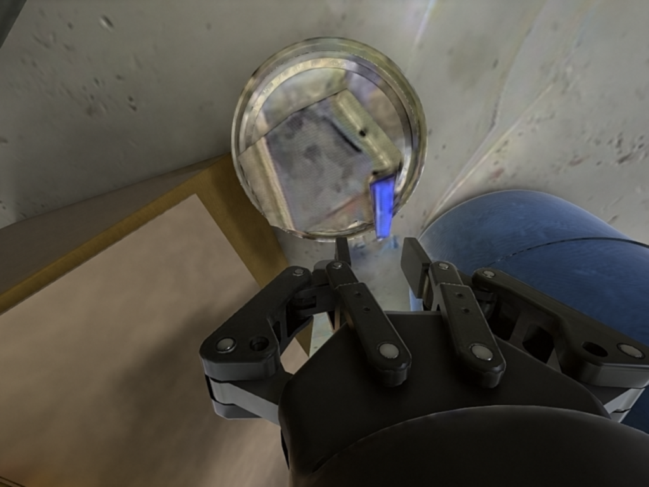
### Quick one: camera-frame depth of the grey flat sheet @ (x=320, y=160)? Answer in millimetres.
about 205mm

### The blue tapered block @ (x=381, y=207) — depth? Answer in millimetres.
about 216mm

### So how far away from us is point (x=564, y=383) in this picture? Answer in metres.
about 0.069m

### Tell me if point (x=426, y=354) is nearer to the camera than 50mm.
no

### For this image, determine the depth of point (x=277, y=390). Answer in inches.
about 2.9in

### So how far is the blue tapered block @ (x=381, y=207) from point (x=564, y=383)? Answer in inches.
about 6.4in

